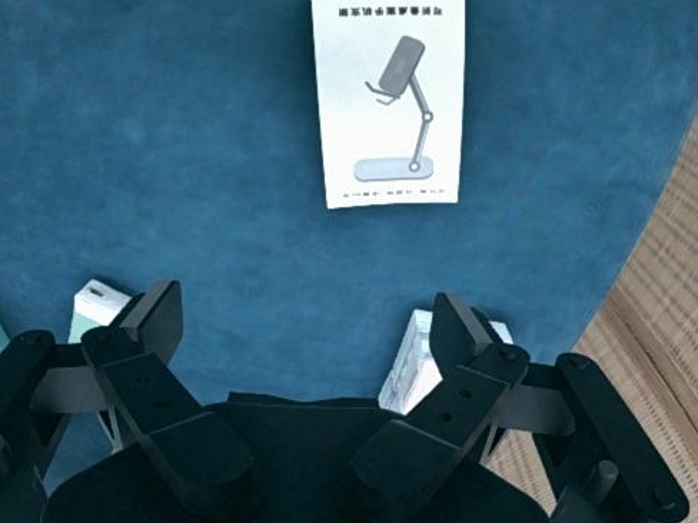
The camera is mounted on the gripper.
> distance from the white product box at [392, 76] to the spot at [692, 127]? Answer in a sentence.
Measured in 3D, the distance from the white product box at [392, 76] to the spot at [692, 127] is 38.3 in.
> Of the spot at [692, 127] and the white product box at [392, 76], which sits deeper in the scene? Answer in a sentence.
When the spot at [692, 127] and the white product box at [392, 76] are compared by camera distance, the farther is the spot at [692, 127].
> Where along the depth axis is the spot at [129, 342], counting from the camera? Answer in a sentence.
Along the camera's viewing axis, the spot at [129, 342] is 3.9 in out.
> So how far is the spot at [129, 342] from the spot at [318, 52]? Answer in a sentence.
Taking depth into account, the spot at [129, 342] and the spot at [318, 52] are 5.7 in apart.
> Roughly how far is the spot at [388, 159] from the spot at [342, 10] in the actual scene? Answer in a sentence.
Between the spot at [388, 159] and the spot at [342, 10], the distance is 2.9 in.
